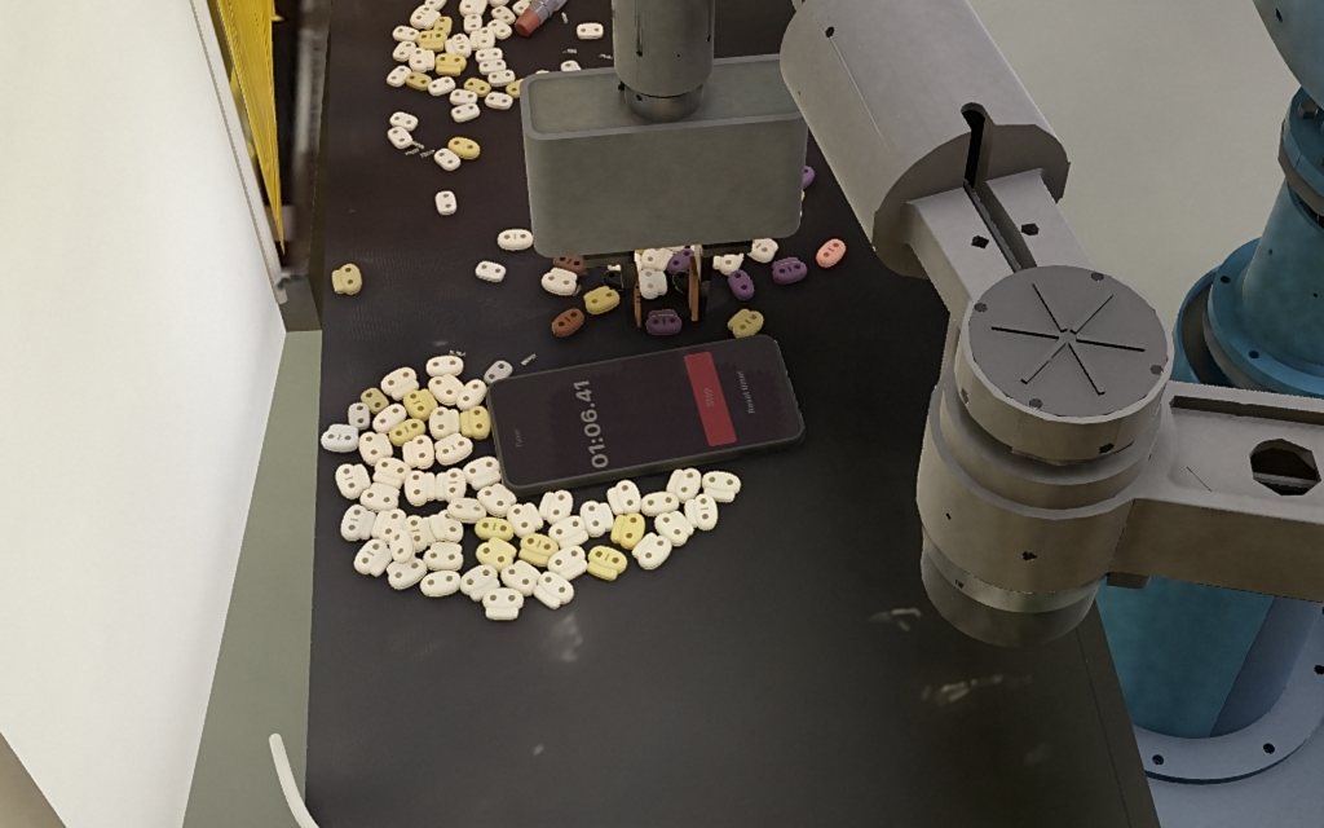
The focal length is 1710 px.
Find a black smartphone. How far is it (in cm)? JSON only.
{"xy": [625, 405], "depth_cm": 91.7}
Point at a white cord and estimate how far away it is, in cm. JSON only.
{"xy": [276, 743], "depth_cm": 83.4}
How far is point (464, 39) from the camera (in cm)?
110.0
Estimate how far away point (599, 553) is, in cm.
86.6
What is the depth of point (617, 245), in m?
0.867
